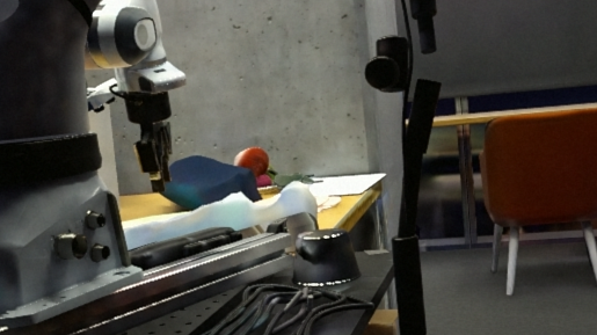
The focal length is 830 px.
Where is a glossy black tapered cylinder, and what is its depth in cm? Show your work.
Location: (330, 260)
Endpoints: (294, 261), (354, 253)
Size in the image = √((354 - 294)² + (261 - 253)²) = 61 px
True size ≈ 6.8 cm
Depth = focal length · true size / size in the image = 830 · 6.8 / 61 = 92.5 cm
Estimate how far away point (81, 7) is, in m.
0.741
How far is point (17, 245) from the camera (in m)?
0.671
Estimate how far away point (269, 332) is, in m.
0.715
